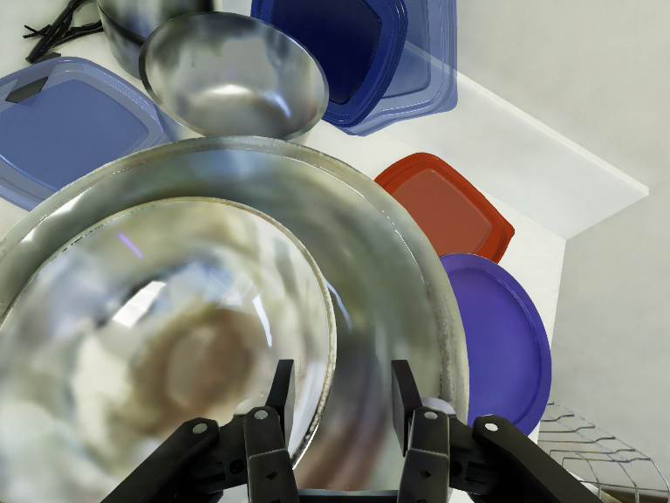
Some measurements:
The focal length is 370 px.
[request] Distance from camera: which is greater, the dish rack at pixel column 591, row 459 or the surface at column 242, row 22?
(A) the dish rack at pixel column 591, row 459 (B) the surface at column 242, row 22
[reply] A
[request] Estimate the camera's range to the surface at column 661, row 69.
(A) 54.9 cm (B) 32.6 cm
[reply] B
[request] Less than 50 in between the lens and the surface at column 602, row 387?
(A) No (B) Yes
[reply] B
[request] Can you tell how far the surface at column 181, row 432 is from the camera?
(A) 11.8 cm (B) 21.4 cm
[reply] A
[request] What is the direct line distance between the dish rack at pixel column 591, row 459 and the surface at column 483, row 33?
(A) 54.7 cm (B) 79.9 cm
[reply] B
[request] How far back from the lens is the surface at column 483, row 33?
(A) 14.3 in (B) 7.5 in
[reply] A
